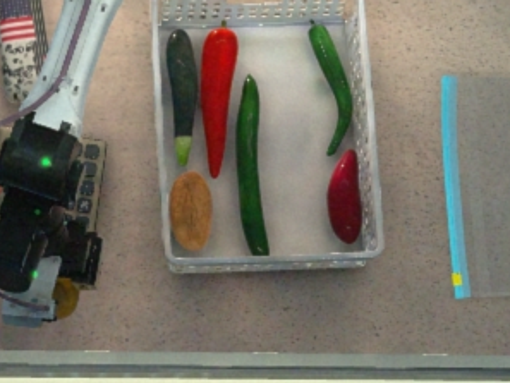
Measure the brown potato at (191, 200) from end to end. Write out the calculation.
Physical span ~ 9.2 cm
Endpoints: (191, 171), (191, 250)
Apparent span = 250 - 171 = 79 px
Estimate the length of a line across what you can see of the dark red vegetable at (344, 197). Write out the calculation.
Physical span ~ 11.0 cm
Endpoints: (344, 153), (344, 243)
Apparent span = 243 - 153 = 90 px
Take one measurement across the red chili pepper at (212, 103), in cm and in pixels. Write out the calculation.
Physical span ~ 16.7 cm
Endpoints: (206, 152), (224, 19)
Apparent span = sqrt((224 - 206)**2 + (152 - 19)**2) = 134 px
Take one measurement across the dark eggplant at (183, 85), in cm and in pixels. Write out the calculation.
Physical span ~ 14.7 cm
Endpoints: (177, 29), (190, 151)
Apparent span = sqrt((190 - 177)**2 + (151 - 29)**2) = 123 px
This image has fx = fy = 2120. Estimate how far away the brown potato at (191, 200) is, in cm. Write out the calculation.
Depth = focal length * physical span / apparent span = 2120 * 9.2 / 79 = 246.9 cm
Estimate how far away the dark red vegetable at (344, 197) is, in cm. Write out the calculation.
Depth = focal length * physical span / apparent span = 2120 * 11.0 / 90 = 259.1 cm
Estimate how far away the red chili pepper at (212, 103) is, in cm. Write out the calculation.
Depth = focal length * physical span / apparent span = 2120 * 16.7 / 134 = 264.2 cm
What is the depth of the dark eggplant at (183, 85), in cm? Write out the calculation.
Depth = focal length * physical span / apparent span = 2120 * 14.7 / 123 = 253.4 cm
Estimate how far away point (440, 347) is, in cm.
245.9
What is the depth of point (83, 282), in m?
2.294
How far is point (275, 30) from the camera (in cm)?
255.1
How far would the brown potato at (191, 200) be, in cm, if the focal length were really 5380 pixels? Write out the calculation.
Depth = focal length * physical span / apparent span = 5380 * 9.2 / 79 = 626.5 cm
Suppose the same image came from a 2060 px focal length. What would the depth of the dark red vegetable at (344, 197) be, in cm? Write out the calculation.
Depth = focal length * physical span / apparent span = 2060 * 11.0 / 90 = 251.8 cm
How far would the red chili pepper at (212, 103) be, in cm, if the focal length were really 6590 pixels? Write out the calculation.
Depth = focal length * physical span / apparent span = 6590 * 16.7 / 134 = 821.3 cm
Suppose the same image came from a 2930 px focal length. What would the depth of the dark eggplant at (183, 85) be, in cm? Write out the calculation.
Depth = focal length * physical span / apparent span = 2930 * 14.7 / 123 = 350.2 cm
